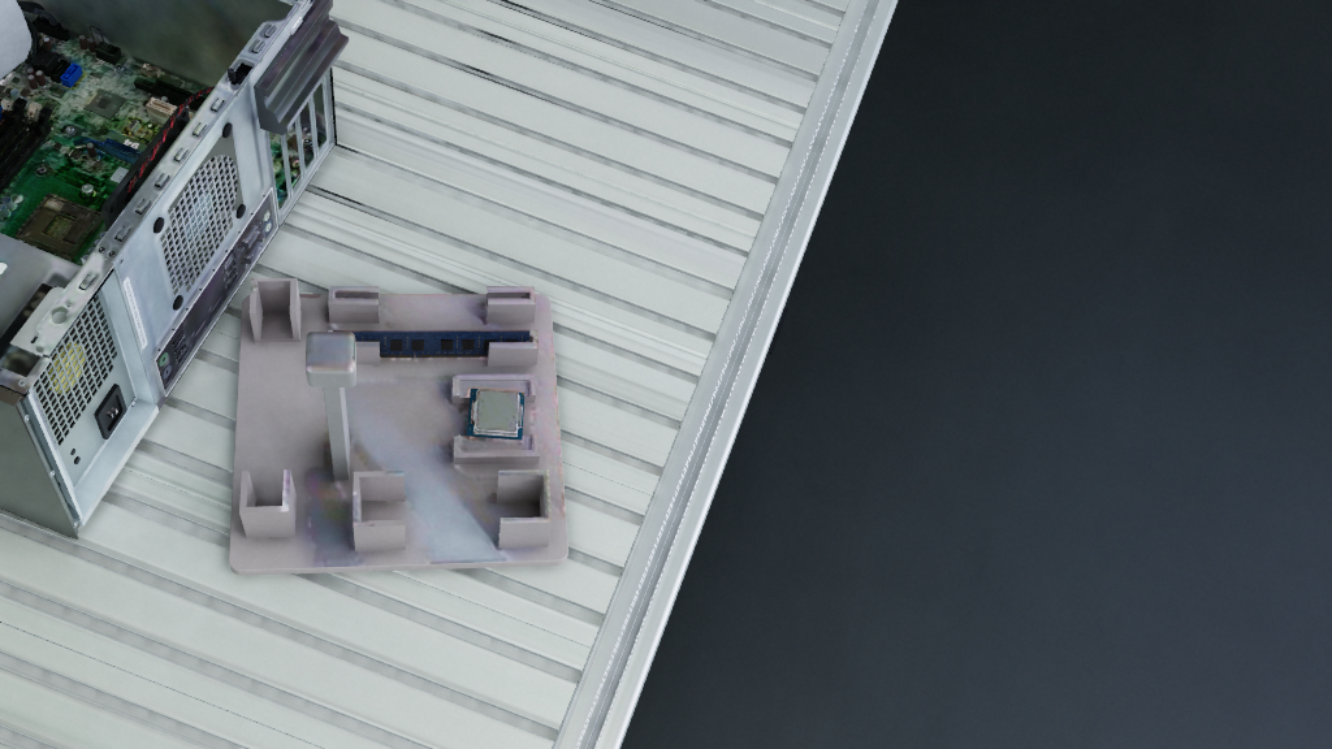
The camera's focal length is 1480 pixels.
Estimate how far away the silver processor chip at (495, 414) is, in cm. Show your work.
Real size ≈ 3.7 cm
Endpoints: (468, 412), (522, 416)
Apparent size = √((522 - 468)² + (416 - 412)²) = 54 px
Depth = focal length × real size / apparent size = 1480 × 3.7 / 54 = 101.4 cm
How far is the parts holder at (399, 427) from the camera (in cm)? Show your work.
Real size ≈ 21.6 cm
Endpoints: (235, 427), (559, 427)
Apparent size = 559 - 235 = 324 px
Depth = focal length × real size / apparent size = 1480 × 21.6 / 324 = 98.7 cm
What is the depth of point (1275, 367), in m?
2.167
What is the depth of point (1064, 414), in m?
2.071
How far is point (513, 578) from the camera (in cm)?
97.0
